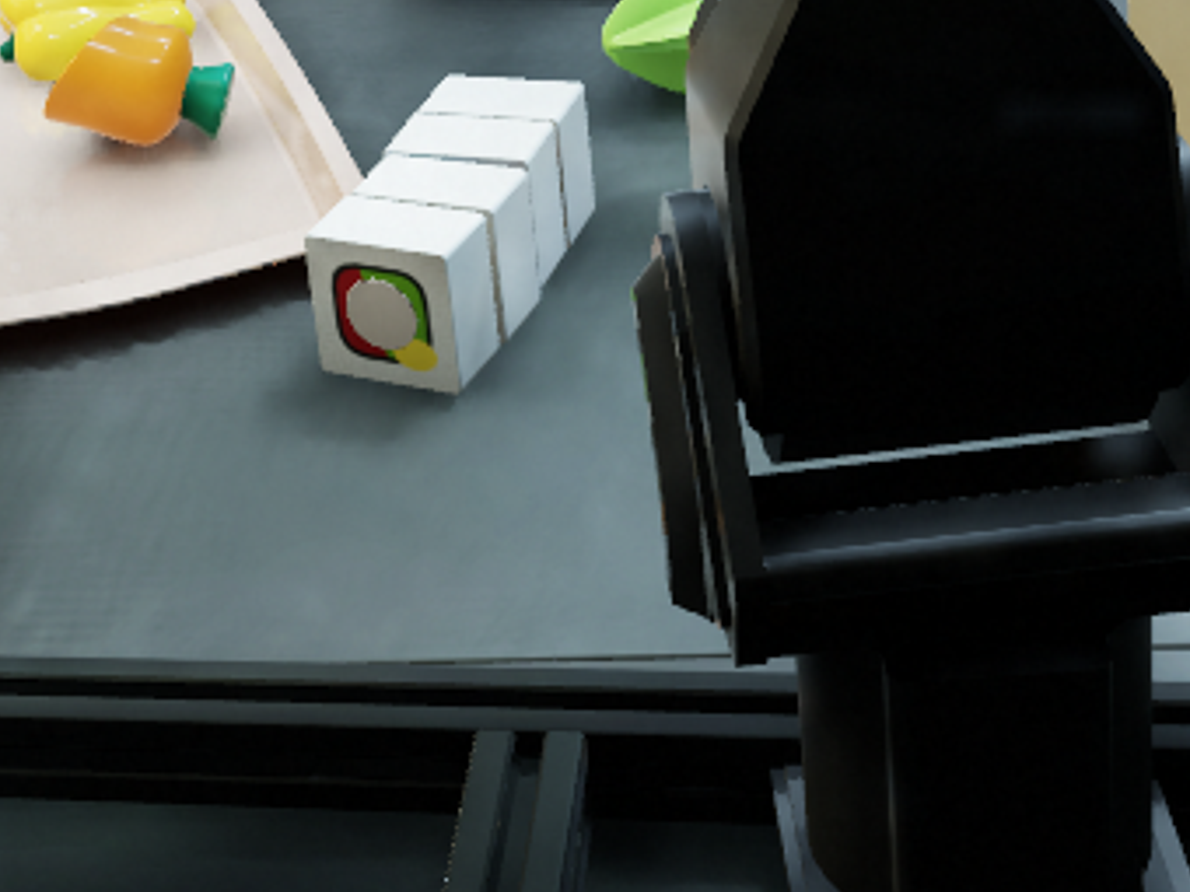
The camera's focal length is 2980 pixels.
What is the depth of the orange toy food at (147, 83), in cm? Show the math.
Physical size ≈ 4.4 cm
Endpoints: (70, 62), (226, 105)
Apparent size = √((226 − 70)² + (105 − 62)²) = 162 px
Depth = focal length × physical size ÷ apparent size = 2980 × 4.4 ÷ 162 = 80.9 cm
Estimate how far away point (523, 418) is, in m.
0.670
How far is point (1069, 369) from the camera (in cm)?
45.9
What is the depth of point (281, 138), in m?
0.812
